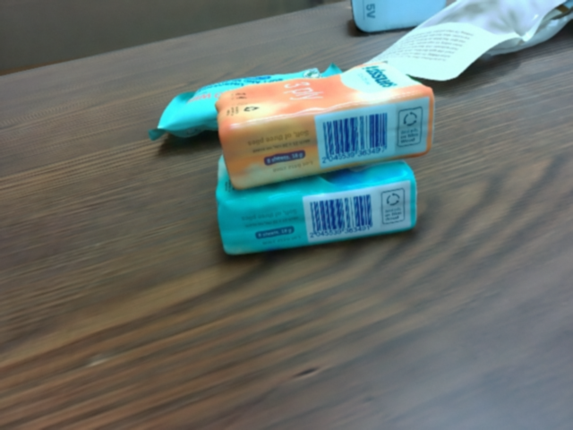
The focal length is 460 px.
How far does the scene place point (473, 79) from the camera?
0.984ft

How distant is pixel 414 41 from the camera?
334 mm

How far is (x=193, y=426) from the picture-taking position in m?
0.12

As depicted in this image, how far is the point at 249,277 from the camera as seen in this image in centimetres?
16.2

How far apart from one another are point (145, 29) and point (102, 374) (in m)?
0.58

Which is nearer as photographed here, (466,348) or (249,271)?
(466,348)

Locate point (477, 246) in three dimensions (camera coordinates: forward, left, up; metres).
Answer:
(0.157, -0.066, -0.011)

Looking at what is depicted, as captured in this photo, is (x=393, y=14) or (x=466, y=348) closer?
(x=466, y=348)

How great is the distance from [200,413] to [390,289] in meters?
0.07

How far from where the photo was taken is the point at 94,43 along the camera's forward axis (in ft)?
1.97

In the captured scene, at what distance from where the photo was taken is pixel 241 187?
6.16 inches

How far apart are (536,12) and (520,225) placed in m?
0.23

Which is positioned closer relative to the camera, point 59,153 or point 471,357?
point 471,357

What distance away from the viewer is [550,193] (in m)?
0.18

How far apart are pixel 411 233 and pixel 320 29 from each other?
1.360ft

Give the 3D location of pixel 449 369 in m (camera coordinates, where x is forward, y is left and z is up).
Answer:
(0.118, -0.042, -0.040)

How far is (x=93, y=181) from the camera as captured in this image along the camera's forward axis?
25.5cm

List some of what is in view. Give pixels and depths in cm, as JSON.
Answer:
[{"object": "orange tissue pack", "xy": [260, 139], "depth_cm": 14.8}]
